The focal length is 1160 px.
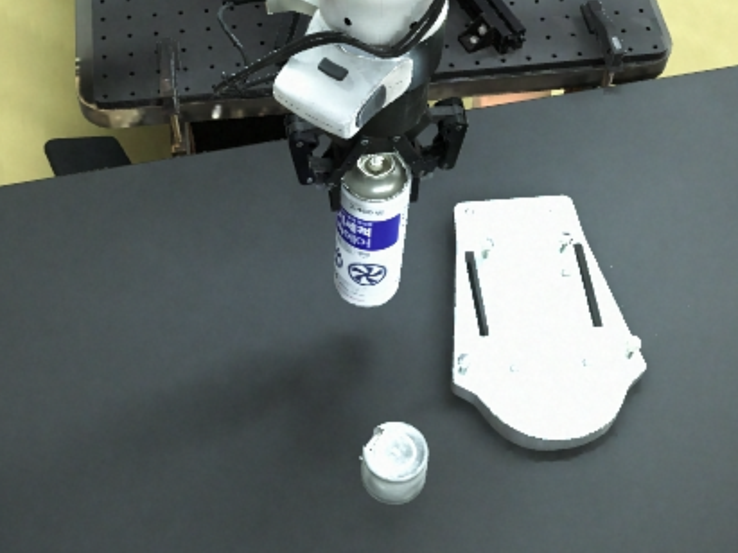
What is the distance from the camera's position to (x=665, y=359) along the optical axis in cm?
113.8

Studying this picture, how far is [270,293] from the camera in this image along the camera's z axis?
46.01 inches

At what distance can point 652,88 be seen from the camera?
52.47 inches

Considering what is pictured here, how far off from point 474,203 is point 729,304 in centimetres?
27.7

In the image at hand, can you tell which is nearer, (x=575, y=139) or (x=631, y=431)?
(x=631, y=431)

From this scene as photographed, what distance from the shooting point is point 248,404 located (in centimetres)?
110.0

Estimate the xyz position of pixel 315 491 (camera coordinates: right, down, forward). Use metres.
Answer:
(-0.049, 0.195, 1.054)

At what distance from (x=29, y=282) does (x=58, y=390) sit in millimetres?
130

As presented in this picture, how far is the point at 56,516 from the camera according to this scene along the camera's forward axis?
3.394 feet

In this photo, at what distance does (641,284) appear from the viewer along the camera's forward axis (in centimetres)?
118.6

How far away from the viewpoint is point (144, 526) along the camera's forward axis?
1031 mm

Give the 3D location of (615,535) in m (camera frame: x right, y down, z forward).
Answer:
(0.220, 0.232, 1.039)

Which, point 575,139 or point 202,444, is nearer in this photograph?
point 202,444

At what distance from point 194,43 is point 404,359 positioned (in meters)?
0.462

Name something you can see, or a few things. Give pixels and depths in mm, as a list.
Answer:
- white mounting plate [557,349]: 1117 mm

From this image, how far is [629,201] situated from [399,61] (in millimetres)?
544

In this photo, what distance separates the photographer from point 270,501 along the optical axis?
1047 millimetres

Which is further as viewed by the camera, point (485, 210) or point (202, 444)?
point (485, 210)
